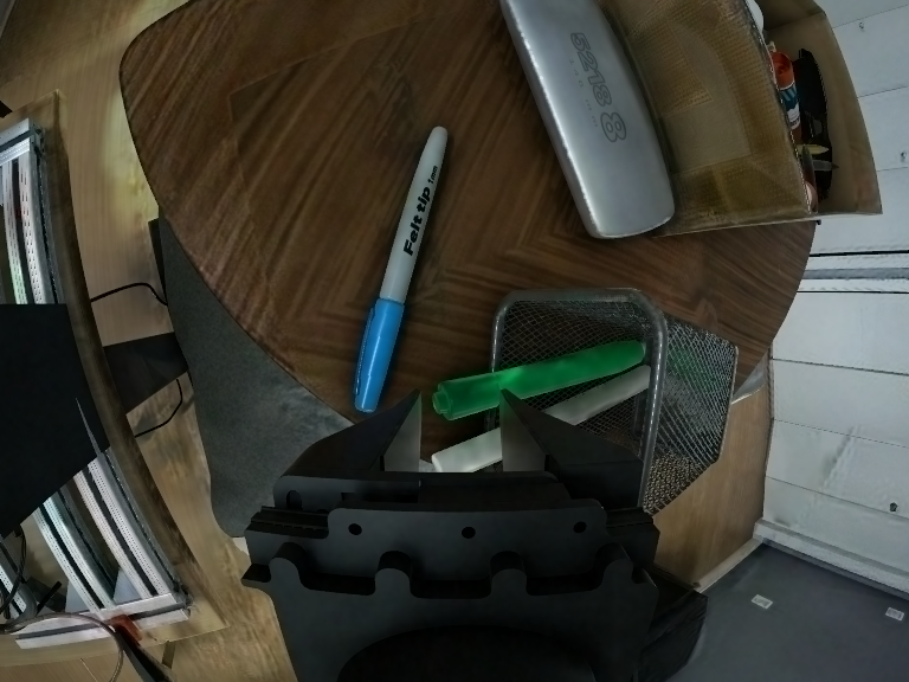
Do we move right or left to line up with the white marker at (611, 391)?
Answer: right
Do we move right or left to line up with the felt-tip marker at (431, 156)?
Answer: left
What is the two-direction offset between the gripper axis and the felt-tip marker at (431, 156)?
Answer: 13 mm to the left / 107 mm up
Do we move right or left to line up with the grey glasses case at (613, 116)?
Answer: right
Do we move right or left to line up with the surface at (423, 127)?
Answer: left
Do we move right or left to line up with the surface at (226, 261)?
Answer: left
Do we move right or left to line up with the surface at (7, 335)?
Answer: left
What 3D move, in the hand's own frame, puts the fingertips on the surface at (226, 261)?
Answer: 103 mm to the left / 59 mm up / 8 mm forward
